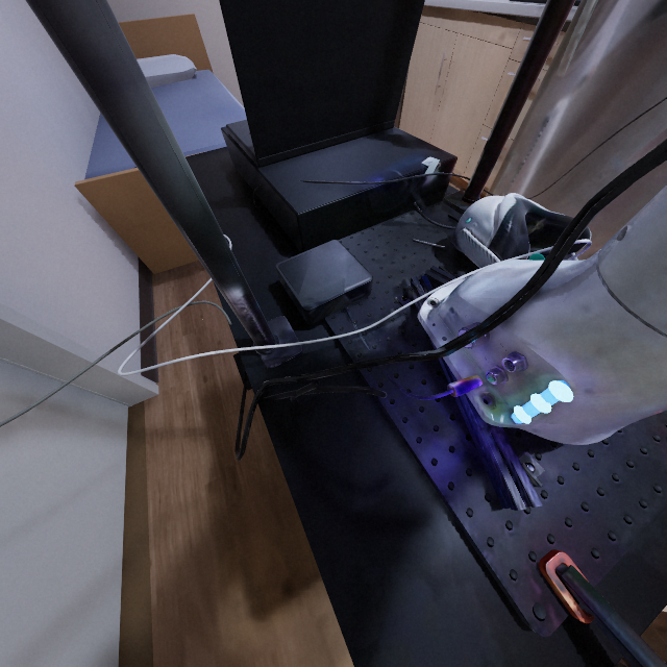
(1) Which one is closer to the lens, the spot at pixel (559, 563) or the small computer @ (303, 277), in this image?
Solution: the spot at pixel (559, 563)
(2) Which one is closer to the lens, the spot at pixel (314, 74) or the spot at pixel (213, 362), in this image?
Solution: the spot at pixel (314, 74)
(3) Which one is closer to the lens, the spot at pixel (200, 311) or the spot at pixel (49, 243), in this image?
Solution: the spot at pixel (49, 243)
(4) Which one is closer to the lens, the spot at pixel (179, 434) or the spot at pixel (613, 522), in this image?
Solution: the spot at pixel (613, 522)
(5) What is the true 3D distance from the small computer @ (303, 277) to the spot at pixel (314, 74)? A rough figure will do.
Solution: 35 centimetres
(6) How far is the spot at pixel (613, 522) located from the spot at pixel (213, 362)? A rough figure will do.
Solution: 130 centimetres
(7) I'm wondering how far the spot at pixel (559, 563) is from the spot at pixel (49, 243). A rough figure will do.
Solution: 148 centimetres
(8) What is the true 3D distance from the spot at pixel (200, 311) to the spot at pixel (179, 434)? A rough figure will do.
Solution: 67 centimetres
